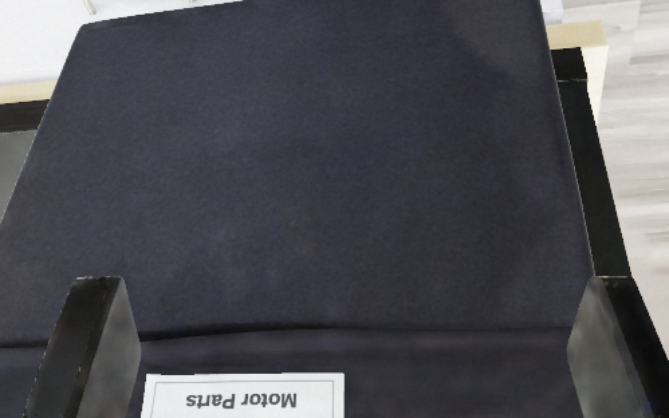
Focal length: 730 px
Prompt: What's the distance to point (x=90, y=2) from the camera position in cm? Reply in plain English.
Response: Seen from the camera, point (x=90, y=2) lies at a depth of 70.4 centimeters.

Prompt: Find the depth of point (x=610, y=295). I need it in cm. Reply in plain English.
Response: Point (x=610, y=295) has a depth from the camera of 11.7 centimeters.

Prompt: From the camera, how far is point (x=502, y=343) in cm? Reply in plain English.
Response: In this image, the depth of point (x=502, y=343) is roughly 32.5 centimeters.

Prompt: dist point (x=168, y=110) to point (x=42, y=87) in cm? Reply in plain English.
Response: The estimated distance from point (x=42, y=87) to point (x=168, y=110) is 28.4 centimeters.

Prompt: Camera-to-point (x=42, y=87) range in cm? Reply in plain English.
Response: The camera's distance to point (x=42, y=87) comes out to 67.1 centimeters.

Prompt: between point (x=11, y=160) and point (x=594, y=14) which is further from camera
Reply in plain English.
Response: For point (x=11, y=160) versus point (x=594, y=14), the deeper object is point (x=594, y=14).

Prompt: Distance of point (x=594, y=14) relative to point (x=11, y=160) in cm? Reply in plain English.
Response: The actual distance between point (x=11, y=160) and point (x=594, y=14) is close to 133.1 centimeters.

